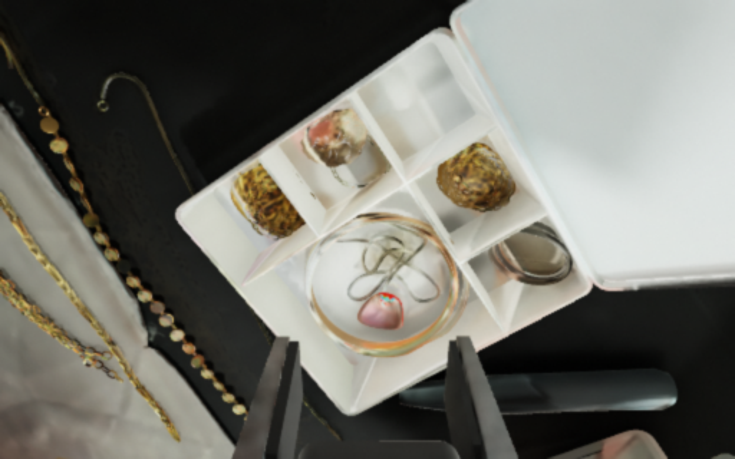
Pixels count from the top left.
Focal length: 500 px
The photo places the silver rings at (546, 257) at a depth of 199 mm.
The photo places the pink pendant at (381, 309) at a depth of 215 mm.
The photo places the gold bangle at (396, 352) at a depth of 218 mm.
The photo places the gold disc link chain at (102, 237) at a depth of 208 mm.
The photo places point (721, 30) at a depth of 115 mm.
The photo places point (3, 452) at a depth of 253 mm.
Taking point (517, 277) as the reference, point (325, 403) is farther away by 39 mm.
